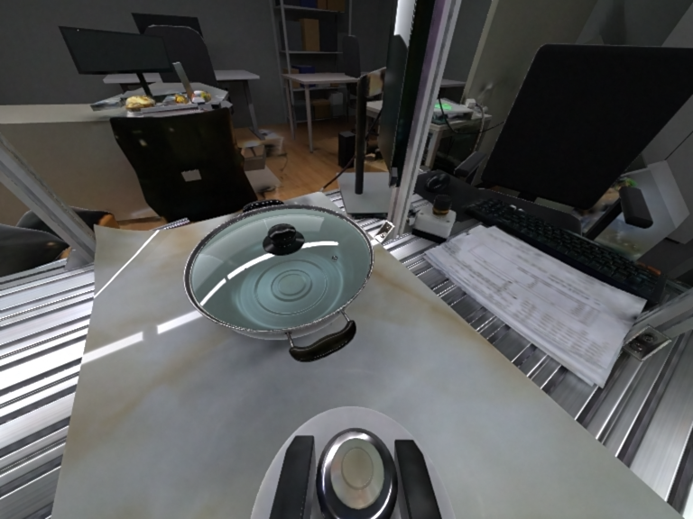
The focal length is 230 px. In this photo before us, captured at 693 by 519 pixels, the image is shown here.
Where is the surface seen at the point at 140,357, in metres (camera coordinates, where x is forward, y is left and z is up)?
(0.310, 0.282, -0.134)

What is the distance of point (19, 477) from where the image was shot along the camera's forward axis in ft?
0.738

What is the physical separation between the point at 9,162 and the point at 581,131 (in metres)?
1.599

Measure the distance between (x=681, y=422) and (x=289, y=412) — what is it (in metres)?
0.474

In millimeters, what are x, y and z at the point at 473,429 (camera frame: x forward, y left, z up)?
(263, -147, -197)

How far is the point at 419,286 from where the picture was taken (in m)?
0.415

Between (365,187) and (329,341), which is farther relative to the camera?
(365,187)

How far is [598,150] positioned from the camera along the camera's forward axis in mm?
928

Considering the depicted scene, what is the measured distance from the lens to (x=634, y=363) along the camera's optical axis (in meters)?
0.325

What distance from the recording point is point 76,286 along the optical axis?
15.51 inches

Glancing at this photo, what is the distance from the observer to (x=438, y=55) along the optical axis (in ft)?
0.992

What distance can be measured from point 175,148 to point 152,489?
1191 mm

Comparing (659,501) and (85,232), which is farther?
(85,232)

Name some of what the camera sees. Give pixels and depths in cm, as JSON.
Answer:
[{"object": "black keyboard", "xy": [632, 281], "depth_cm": 41.3}, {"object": "clear glass lid", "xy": [245, 263], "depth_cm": 30.7}, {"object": "mouse", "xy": [442, 184], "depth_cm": 67.0}, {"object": "pot", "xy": [316, 349], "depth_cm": 24.2}, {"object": "stop switch", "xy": [443, 219], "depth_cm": 49.0}]

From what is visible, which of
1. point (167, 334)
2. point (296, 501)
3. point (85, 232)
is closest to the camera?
point (296, 501)

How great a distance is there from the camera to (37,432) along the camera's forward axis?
0.250 metres

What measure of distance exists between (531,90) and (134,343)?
4.924 ft

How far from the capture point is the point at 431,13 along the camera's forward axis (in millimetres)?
204
